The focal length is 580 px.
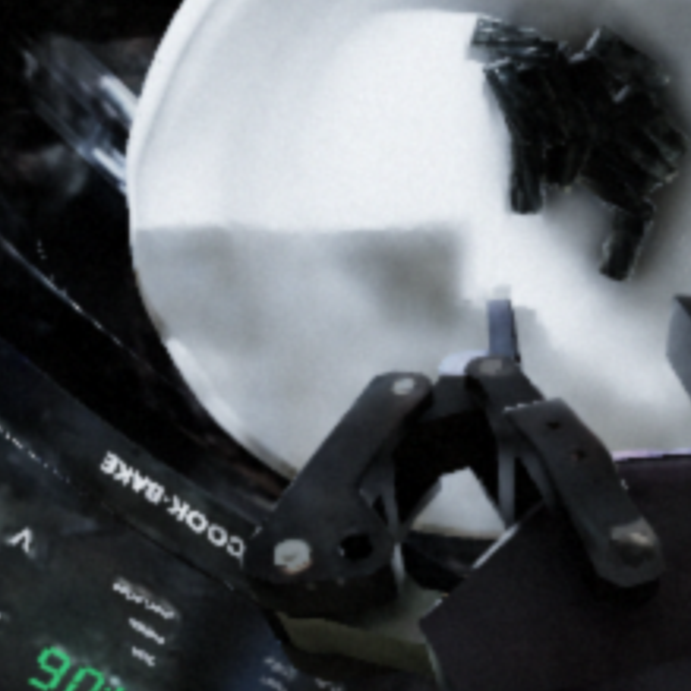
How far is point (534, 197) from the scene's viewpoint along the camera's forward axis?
270mm

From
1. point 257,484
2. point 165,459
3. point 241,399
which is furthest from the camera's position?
point 257,484

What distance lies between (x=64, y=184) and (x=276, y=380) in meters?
0.163

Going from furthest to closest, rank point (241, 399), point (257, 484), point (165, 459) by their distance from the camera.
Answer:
point (257, 484), point (165, 459), point (241, 399)

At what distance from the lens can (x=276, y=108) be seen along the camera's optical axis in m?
0.233

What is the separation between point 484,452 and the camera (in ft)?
0.392

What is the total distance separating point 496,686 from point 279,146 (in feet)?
0.780

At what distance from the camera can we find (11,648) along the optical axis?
0.480 ft

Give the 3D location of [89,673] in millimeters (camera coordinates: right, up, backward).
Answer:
(-91, -102, -157)

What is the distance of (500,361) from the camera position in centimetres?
11.9

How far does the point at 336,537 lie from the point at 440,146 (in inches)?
9.45

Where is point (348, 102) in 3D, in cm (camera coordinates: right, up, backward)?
(-0.3, 12.0, -27.2)

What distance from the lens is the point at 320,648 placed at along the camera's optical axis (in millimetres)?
82

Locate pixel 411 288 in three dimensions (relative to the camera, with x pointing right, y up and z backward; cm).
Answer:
(3.7, 3.2, -32.2)

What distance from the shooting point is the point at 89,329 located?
0.253 metres

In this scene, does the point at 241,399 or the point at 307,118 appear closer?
the point at 241,399

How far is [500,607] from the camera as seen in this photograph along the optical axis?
0.068 m

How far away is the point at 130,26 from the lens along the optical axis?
268mm

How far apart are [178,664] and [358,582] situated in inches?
5.59

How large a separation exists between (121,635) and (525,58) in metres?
0.282

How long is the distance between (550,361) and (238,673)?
220 mm

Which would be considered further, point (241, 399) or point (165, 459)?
point (165, 459)
